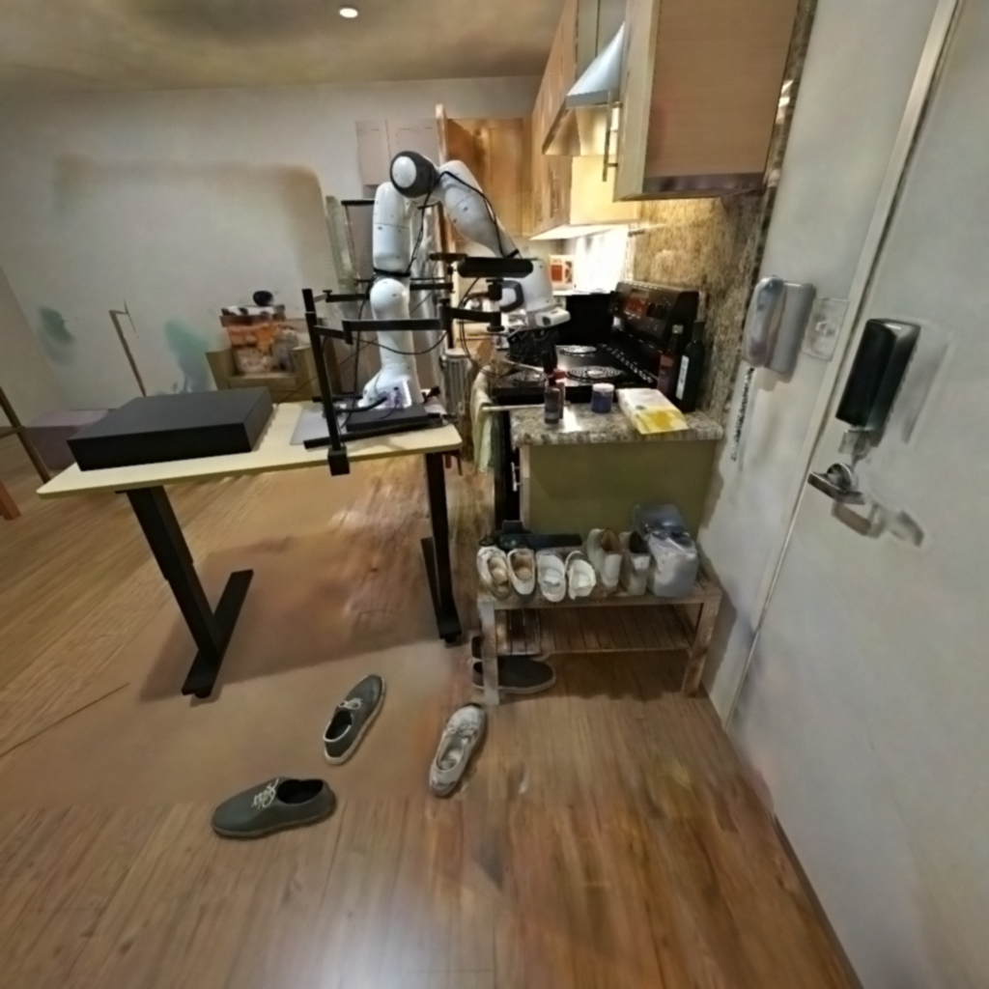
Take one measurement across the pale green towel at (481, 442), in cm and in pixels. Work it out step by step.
Real span ≈ 37.6 cm
Endpoints: (481, 383), (481, 474)
Span in the image = 474 − 383 = 91 px
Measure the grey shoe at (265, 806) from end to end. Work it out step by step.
Real span ≈ 31.3 cm
Endpoints: (210, 821), (332, 790)
Span in the image = √((332 − 210)² + (821 − 790)²) = 126 px
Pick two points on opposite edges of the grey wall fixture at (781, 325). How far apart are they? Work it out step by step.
Real span ≈ 12.4 cm
Endpoints: (746, 316), (802, 331)
Span in the image = √((802 − 746)² + (331 − 316)²) = 58 px
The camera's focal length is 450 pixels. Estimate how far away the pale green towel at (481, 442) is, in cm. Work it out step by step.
Depth = focal length × real span ÷ span in the image = 450 × 37.6 ÷ 91 = 185.9 cm
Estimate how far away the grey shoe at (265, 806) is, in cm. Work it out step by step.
Depth = focal length × real span ÷ span in the image = 450 × 31.3 ÷ 126 = 111.8 cm
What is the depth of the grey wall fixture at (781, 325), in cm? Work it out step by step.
Depth = focal length × real span ÷ span in the image = 450 × 12.4 ÷ 58 = 96.2 cm
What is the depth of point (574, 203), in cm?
193.2
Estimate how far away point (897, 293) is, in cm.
73.8
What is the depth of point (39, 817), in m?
1.229
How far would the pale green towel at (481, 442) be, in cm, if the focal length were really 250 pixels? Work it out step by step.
Depth = focal length × real span ÷ span in the image = 250 × 37.6 ÷ 91 = 103.3 cm
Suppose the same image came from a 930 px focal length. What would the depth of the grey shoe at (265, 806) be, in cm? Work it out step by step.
Depth = focal length × real span ÷ span in the image = 930 × 31.3 ÷ 126 = 231.0 cm
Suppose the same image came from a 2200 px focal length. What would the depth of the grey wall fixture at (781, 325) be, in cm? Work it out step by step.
Depth = focal length × real span ÷ span in the image = 2200 × 12.4 ÷ 58 = 470.3 cm
